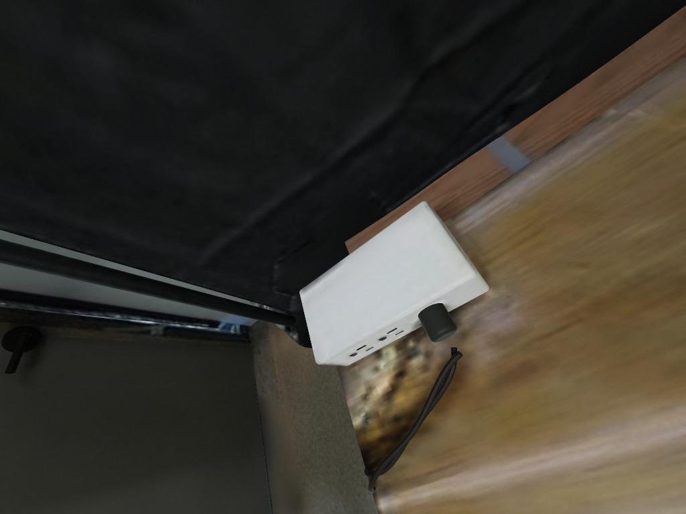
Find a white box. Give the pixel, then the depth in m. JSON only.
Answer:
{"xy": [343, 305], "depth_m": 0.222}

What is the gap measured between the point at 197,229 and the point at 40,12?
0.181m

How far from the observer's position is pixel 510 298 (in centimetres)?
19.5

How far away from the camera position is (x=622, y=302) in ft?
0.528

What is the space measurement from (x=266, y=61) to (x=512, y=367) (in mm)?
261

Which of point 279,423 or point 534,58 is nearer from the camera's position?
point 534,58

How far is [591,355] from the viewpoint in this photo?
16.2cm

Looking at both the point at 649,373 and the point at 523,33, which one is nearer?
the point at 649,373

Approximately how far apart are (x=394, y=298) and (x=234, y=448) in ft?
4.839

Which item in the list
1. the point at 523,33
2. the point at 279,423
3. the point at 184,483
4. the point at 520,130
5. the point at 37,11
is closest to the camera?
the point at 37,11

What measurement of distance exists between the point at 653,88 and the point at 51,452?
1.492 metres

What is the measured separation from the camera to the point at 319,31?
0.574 feet

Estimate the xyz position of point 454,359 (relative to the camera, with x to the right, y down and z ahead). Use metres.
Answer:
(0.070, 0.065, 0.172)

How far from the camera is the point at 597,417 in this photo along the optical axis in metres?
0.153

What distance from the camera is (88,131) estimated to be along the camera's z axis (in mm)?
202

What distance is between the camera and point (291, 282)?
44.1 cm

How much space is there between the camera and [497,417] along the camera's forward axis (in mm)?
179

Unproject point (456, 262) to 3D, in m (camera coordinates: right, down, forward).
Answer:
(0.074, 0.004, 0.178)
